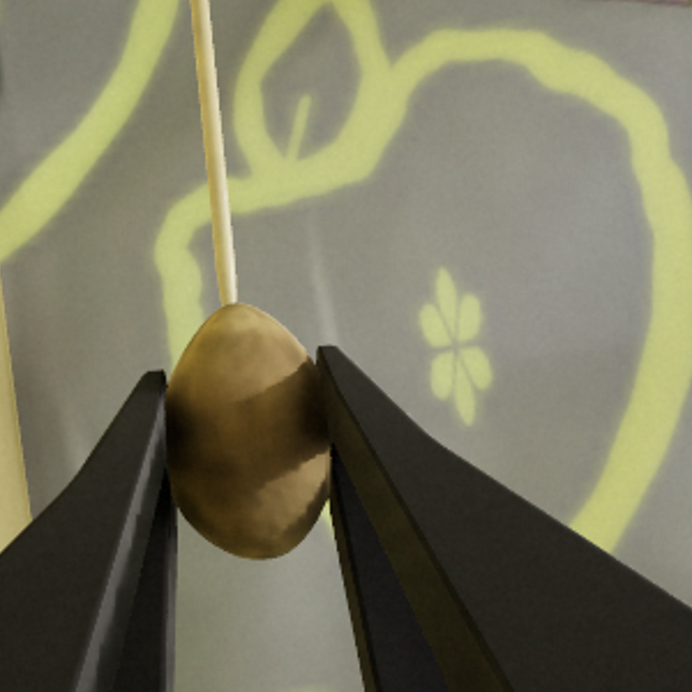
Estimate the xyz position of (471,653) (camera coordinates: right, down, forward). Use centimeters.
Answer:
(0.8, 2.1, 5.6)

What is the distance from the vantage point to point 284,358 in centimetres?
10.5

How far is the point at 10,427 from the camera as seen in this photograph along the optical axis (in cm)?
25.0

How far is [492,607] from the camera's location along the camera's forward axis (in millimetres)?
57

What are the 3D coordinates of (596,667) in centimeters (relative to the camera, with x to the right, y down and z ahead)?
(1.6, 2.0, 5.2)

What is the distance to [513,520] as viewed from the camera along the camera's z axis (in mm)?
68

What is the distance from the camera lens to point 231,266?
11.4cm

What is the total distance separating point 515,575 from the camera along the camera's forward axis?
0.200 ft

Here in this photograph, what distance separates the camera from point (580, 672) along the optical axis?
52 mm

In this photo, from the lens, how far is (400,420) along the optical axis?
87 mm

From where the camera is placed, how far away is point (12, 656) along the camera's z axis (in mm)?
55
